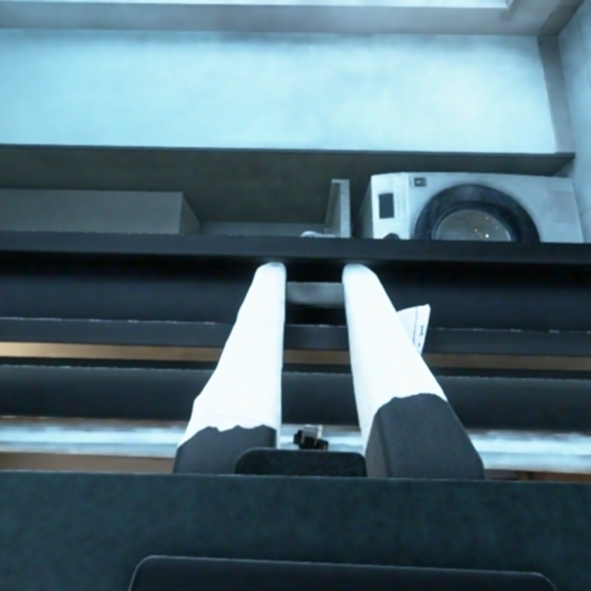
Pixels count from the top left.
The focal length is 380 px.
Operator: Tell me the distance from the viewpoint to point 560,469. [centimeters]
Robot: 117.0 centimeters
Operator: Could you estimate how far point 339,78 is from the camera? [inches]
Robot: 64.5 inches
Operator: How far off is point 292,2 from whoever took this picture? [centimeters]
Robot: 157.5 centimeters
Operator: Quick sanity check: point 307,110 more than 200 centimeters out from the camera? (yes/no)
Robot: no
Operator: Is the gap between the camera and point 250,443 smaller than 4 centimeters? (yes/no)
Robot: no
